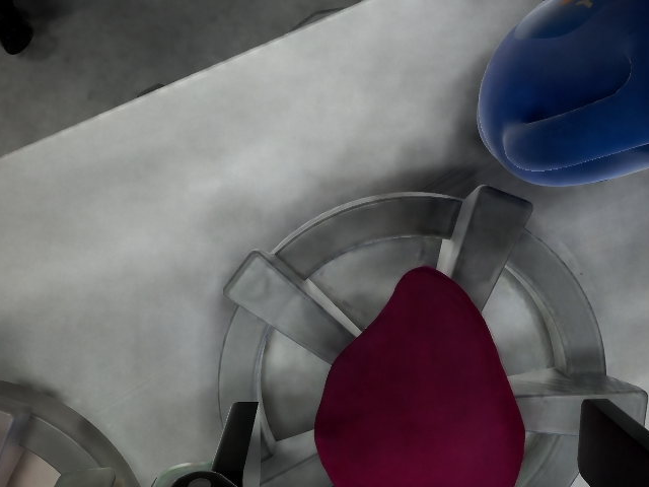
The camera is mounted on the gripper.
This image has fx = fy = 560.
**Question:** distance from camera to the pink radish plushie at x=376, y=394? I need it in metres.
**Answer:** 0.139 metres.

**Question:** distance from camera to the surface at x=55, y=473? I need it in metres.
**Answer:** 0.196 metres.

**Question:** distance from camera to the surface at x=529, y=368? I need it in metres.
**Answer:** 0.192 metres.

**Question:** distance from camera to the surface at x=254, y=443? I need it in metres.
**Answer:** 0.134 metres.

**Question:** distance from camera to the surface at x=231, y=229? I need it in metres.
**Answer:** 0.190 metres.

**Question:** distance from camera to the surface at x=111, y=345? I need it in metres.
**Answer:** 0.195 metres.

